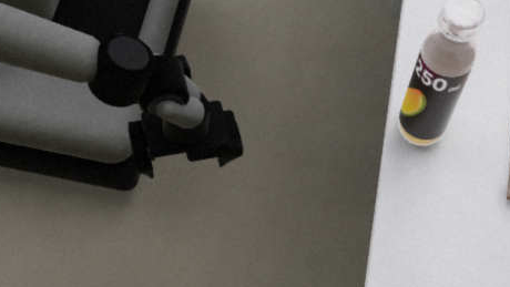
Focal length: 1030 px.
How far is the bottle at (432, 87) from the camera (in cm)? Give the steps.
Physical size ~ 4.9 cm
Edge pixels: (410, 80), (459, 97)
Size in pixels = sqrt((459 - 410)**2 + (97 - 80)**2) = 52 px
Distance from the camera = focal length * physical size / size in pixels = 1030 * 4.9 / 52 = 97.1 cm
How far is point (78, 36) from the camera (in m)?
1.110
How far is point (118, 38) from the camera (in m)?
1.123
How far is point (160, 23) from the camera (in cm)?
177.2
